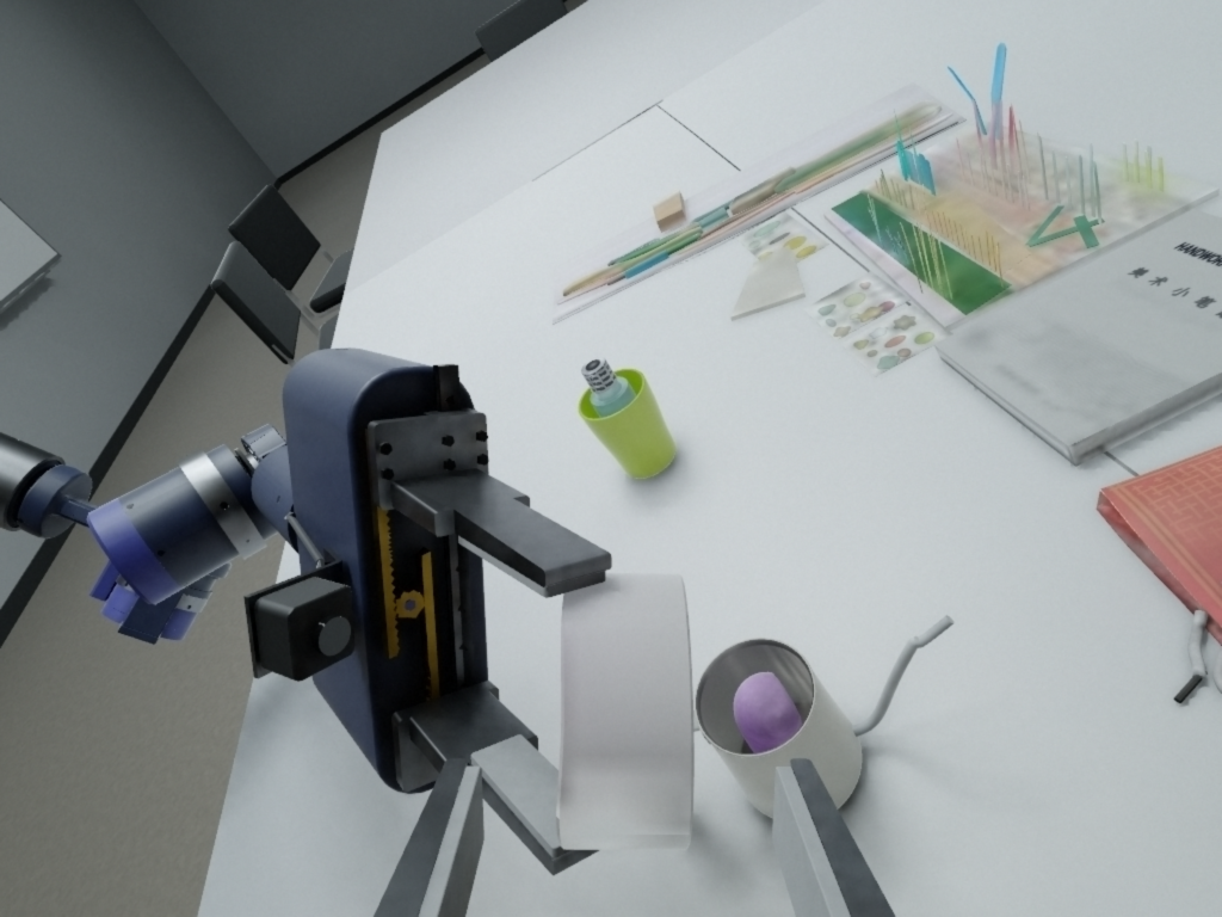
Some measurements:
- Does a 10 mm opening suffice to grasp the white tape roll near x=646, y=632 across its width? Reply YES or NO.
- NO
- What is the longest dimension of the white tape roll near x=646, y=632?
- 61 mm
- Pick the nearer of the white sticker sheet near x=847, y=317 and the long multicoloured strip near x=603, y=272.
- the white sticker sheet
